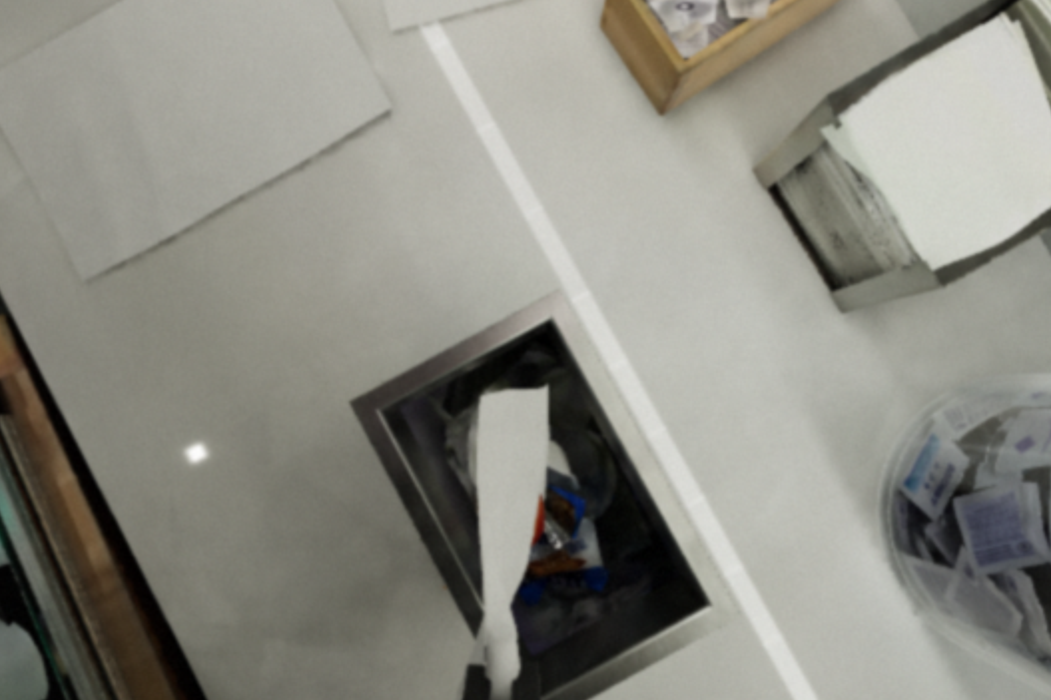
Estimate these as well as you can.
distant one of the napkin at (x=920, y=146), the white tissue at (x=527, y=441)	The napkin
required jaw opening for the napkin at (x=920, y=146)	117 millimeters
the wooden box depth from viewpoint	417 millimeters
